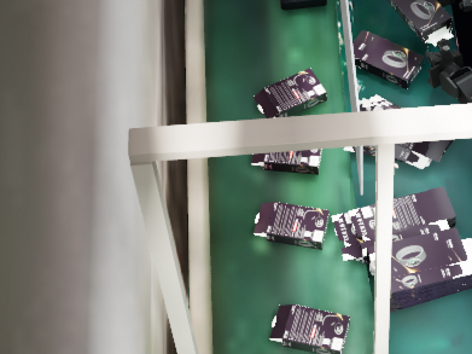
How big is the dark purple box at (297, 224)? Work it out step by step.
True size ≈ 19.5 cm
Edge pixels: (256, 218), (327, 230)
Apparent size = sqrt((327 - 256)^2 + (230 - 218)^2) = 72 px
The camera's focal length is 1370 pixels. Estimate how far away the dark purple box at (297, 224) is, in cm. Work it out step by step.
Depth = focal length * true size / apparent size = 1370 * 19.5 / 72 = 371.0 cm
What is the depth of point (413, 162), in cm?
364.5
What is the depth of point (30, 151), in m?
1.936
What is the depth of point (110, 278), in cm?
263.4
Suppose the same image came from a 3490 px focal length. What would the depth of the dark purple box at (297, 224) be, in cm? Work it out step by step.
Depth = focal length * true size / apparent size = 3490 * 19.5 / 72 = 945.2 cm
